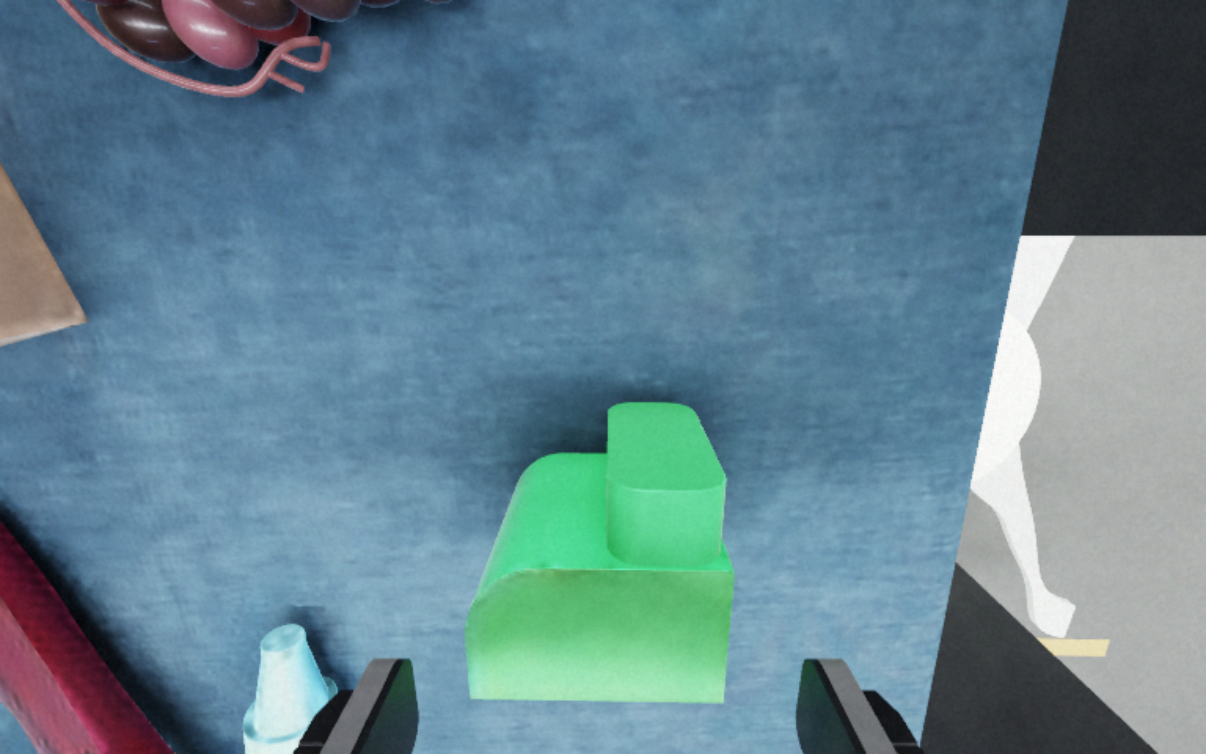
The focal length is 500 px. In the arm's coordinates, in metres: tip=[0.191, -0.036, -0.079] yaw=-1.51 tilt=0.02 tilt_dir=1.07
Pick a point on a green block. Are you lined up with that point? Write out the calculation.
Green block: at (658, 569)
Where the gripper would land: (607, 645)
Offset right in the picture ≈ 0.012 m
Offset up in the picture ≈ 0.020 m
Picture right, in the arm's axes = (cos(yaw), sin(yaw)) = (cos(-1.51), sin(-1.51)) = (0.061, -0.998)
Picture up, in the arm's axes = (-sin(yaw), cos(yaw)) = (0.998, 0.061)
Move = offset right × picture right + offset up × picture up = 0.012 × (0.061, -0.998) + 0.020 × (0.998, 0.061) = (0.021, -0.011) m
Target = tip + move = (0.191, -0.036) + (0.021, -0.011) = (0.212, -0.047) m
Length of the move = √(0.021² + (-0.011)²) = 0.024 m
Lined up (within 0.02 m)? 0.024 ≥ 0.02, so no
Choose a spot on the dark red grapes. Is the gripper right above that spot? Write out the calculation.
Dark red grapes: at (223, 33)
Where the gripper would land: (607, 645)
Offset right in the picture ≈ -0.094 m
Offset up in the picture ≈ 0.139 m
Picture right, in the arm's axes = (cos(yaw), sin(yaw)) = (cos(-1.51), sin(-1.51)) = (0.061, -0.998)
Picture up, in the arm's axes = (-sin(yaw), cos(yaw)) = (0.998, 0.061)
Move = offset right × picture right + offset up × picture up = -0.094 × (0.061, -0.998) + 0.139 × (0.998, 0.061) = (0.133, 0.102) m
Target = tip + move = (0.191, -0.036) + (0.133, 0.102) = (0.324, 0.066) m
Length of the move = √(0.133² + 0.102²) = 0.168 m
Lined up (within 0.02 m)? 0.168 ≥ 0.02, so no
